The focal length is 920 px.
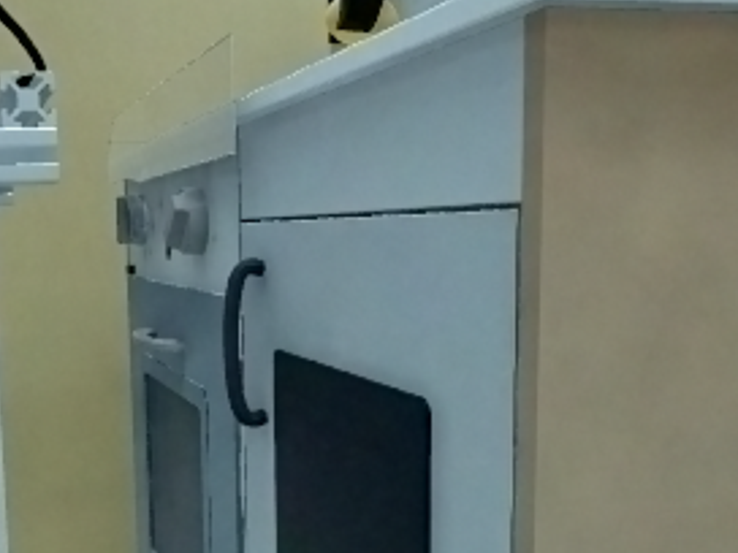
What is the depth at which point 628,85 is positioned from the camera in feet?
0.95

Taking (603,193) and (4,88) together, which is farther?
(4,88)

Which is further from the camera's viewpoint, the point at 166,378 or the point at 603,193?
the point at 166,378

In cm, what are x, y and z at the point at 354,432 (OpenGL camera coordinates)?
(-0.7, -6.6, -39.0)

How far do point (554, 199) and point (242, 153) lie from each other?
0.895ft

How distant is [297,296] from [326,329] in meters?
0.04

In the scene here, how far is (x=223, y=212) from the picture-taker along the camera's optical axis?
0.56 meters

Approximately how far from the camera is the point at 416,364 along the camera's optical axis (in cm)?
34.6

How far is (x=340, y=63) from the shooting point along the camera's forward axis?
1.237 ft

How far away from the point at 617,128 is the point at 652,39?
1.06 inches

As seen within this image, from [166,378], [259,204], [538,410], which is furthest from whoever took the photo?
[166,378]

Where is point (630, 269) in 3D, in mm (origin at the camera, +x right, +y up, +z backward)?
(73, 1, -292)

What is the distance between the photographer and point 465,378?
316 millimetres

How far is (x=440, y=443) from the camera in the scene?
1.087 feet

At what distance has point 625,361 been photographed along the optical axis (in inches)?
11.55

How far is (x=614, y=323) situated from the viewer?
291 millimetres

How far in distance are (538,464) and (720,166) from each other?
0.10 meters
